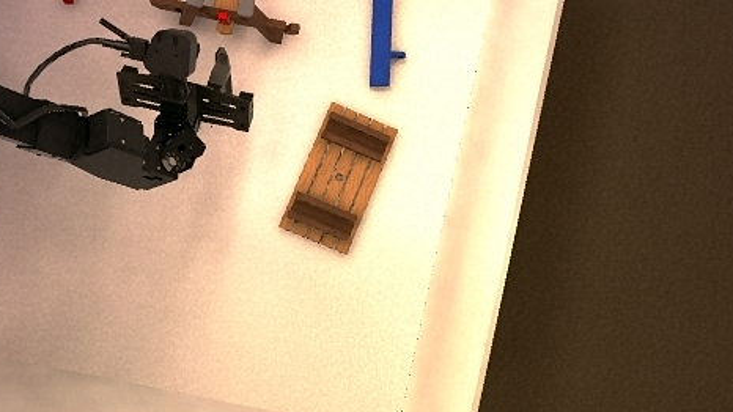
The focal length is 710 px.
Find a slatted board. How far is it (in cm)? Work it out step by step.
Position in the image: (337, 123)
Edge pixels: (312, 240), (364, 115)
Apparent size = √((364 − 312)² + (240 − 115)²) = 135 px
Actual size ≈ 19.0 cm
Depth = focal length × actual size / apparent size = 710 × 19.0 / 135 = 99.9 cm
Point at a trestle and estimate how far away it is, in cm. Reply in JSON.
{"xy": [186, 10], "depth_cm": 91.9}
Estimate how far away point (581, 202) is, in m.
1.802
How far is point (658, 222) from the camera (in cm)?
182.5
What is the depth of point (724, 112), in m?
1.863
